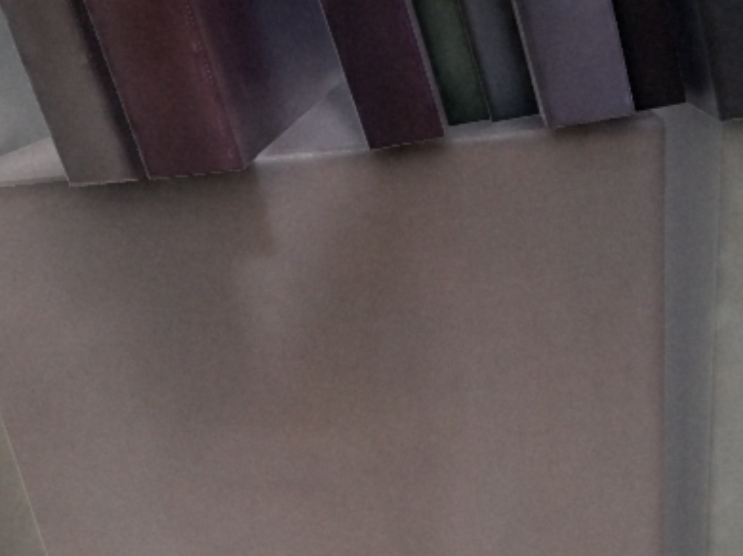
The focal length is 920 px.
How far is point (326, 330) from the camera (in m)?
0.155
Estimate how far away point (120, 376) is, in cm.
16.0
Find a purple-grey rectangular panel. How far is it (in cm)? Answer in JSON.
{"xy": [557, 58], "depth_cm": 13.4}
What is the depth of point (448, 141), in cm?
14.2
